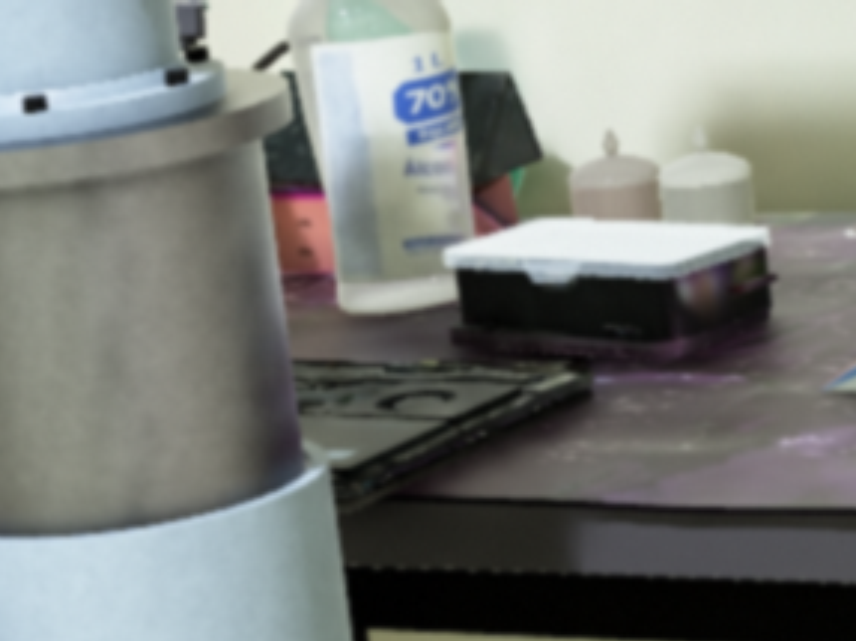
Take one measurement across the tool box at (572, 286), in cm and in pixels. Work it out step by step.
True size ~ 16.8 cm
Opposite edges: (456, 281), (772, 295)
Size in pixels = sqrt((772 - 456)**2 + (295 - 281)**2) = 316 px
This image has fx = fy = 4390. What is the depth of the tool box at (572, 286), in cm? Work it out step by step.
Depth = focal length * true size / size in pixels = 4390 * 16.8 / 316 = 233.4 cm
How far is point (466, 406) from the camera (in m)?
2.10
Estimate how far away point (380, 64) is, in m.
2.39
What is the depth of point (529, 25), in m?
2.68
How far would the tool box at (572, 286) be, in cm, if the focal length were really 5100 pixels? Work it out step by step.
Depth = focal length * true size / size in pixels = 5100 * 16.8 / 316 = 271.1 cm
